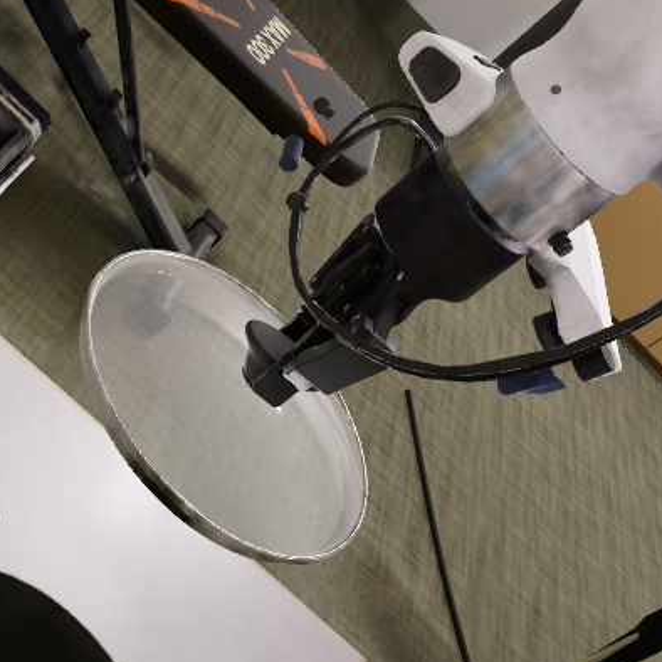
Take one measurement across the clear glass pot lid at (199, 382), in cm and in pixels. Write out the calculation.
Physical size ≈ 22.8 cm
Endpoints: (110, 262), (328, 557)
Apparent size = √((328 - 110)² + (557 - 262)²) = 367 px
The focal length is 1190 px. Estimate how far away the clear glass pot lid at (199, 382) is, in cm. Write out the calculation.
Distance = focal length · physical size / apparent size = 1190 · 22.8 / 367 = 73.9 cm
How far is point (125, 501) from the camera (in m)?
0.967
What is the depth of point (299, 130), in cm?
174.6
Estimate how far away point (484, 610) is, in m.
2.158
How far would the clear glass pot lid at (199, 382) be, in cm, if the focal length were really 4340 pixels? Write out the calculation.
Distance = focal length · physical size / apparent size = 4340 · 22.8 / 367 = 269.6 cm
